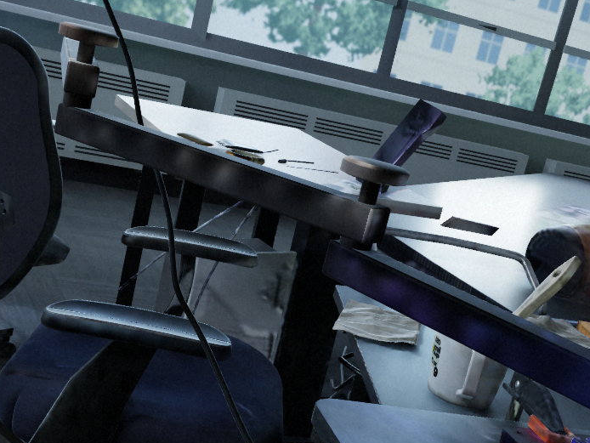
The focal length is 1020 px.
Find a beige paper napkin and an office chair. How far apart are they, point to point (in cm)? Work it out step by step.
Beige paper napkin: at (362, 316), depth ≈ 135.1 cm
Office chair: at (46, 394), depth ≈ 145.7 cm
Offset across the image ≈ 46.5 cm
Depth offset = 145.7 − 135.1 = 10.6 cm
Straight-line distance = √(offset across the image² + depth offset²) = √(46.5² + 10.6²) = 47.7 cm
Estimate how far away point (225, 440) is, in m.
1.479
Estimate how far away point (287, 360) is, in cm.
251.0
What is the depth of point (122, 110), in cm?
256.7
